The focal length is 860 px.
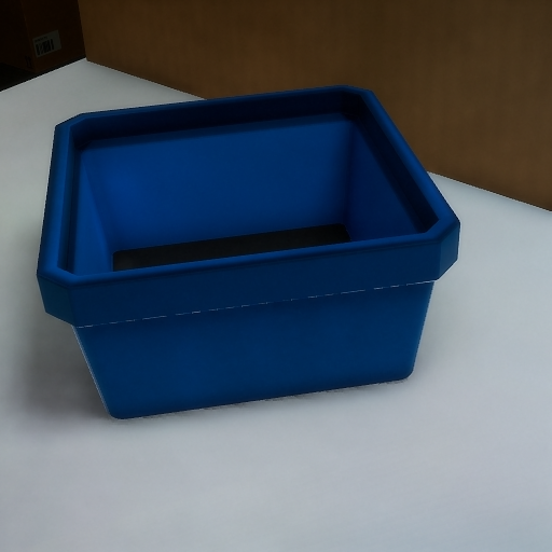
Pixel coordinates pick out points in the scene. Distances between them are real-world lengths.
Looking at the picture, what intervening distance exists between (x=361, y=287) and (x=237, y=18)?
0.227 metres

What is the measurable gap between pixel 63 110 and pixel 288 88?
0.124 meters

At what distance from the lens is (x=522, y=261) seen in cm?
31.3

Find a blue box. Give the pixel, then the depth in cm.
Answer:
(175, 223), 32.5 cm

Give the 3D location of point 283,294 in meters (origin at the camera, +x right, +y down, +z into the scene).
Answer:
(0.002, 0.005, 0.225)

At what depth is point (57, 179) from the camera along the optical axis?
264mm

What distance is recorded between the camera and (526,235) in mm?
327

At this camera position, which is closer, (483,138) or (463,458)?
(463,458)

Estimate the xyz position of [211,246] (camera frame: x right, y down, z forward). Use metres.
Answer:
(-0.024, -0.011, 0.326)

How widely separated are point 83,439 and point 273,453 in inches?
2.18

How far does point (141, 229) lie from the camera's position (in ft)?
1.063

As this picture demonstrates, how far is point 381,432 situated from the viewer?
244 mm

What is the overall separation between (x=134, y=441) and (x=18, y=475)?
1.28 inches

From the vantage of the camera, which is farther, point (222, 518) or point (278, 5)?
point (278, 5)

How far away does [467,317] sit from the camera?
287 millimetres

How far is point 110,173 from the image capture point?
312 mm

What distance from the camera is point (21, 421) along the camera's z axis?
10.07 inches

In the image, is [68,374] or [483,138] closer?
[68,374]
